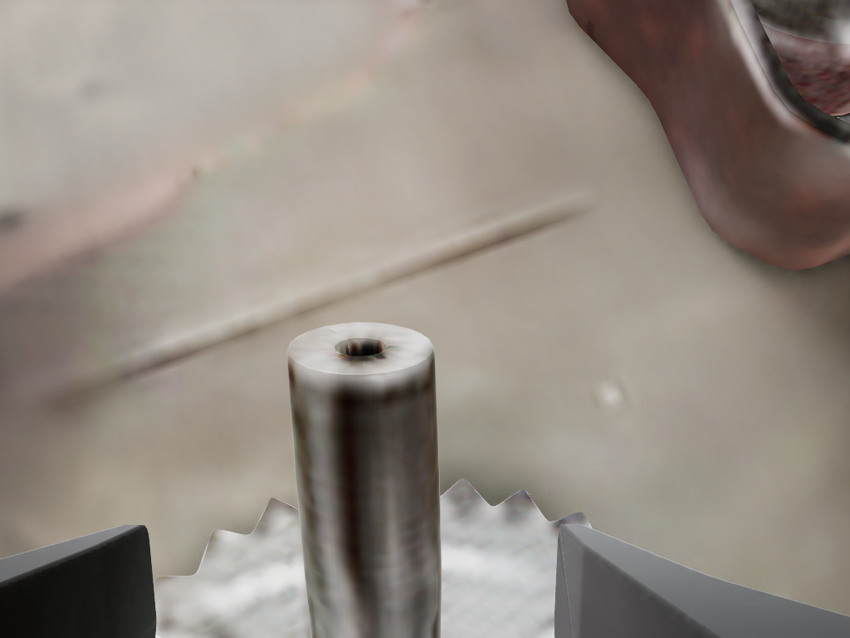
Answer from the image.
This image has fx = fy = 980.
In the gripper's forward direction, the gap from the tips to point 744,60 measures 8 cm.
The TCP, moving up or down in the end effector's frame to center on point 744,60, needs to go 5 cm up.
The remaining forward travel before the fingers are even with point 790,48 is 10 cm.
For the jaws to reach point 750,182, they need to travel 7 cm to the right, 3 cm up and 9 cm forward.
